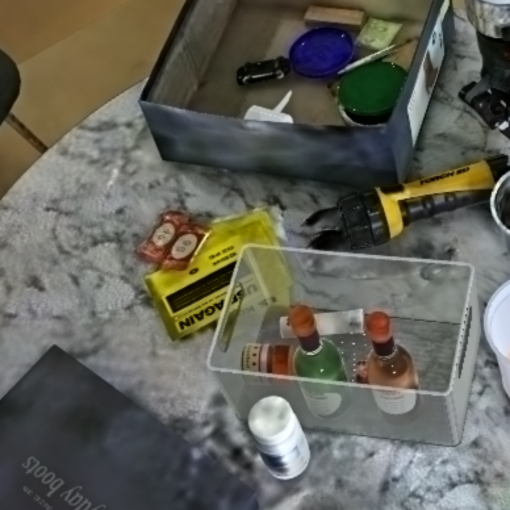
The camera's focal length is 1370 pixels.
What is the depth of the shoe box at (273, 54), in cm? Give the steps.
Actual span ≈ 33.5 cm
Edge pixels: (167, 40), (438, 77)
Span in pixels = √((438 - 167)² + (77 - 40)²) = 274 px
Distance = focal length · actual span / span in pixels = 1370 · 33.5 / 274 = 167.5 cm
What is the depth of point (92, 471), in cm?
143.0
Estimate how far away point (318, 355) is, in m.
1.376
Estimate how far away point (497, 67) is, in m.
1.336
